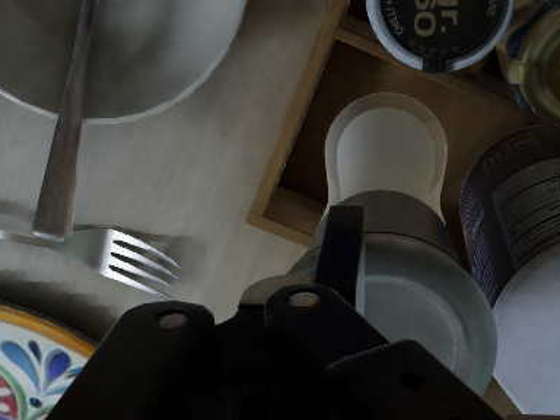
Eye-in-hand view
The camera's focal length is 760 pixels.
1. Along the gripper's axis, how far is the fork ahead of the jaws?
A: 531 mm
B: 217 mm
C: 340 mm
B
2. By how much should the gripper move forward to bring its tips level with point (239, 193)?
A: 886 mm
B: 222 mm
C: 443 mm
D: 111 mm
B
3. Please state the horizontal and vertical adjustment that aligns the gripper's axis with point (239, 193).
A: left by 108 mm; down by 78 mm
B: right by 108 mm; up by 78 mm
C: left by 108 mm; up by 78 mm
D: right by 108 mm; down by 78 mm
A
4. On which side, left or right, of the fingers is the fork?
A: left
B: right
A
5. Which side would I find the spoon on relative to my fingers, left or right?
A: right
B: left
B
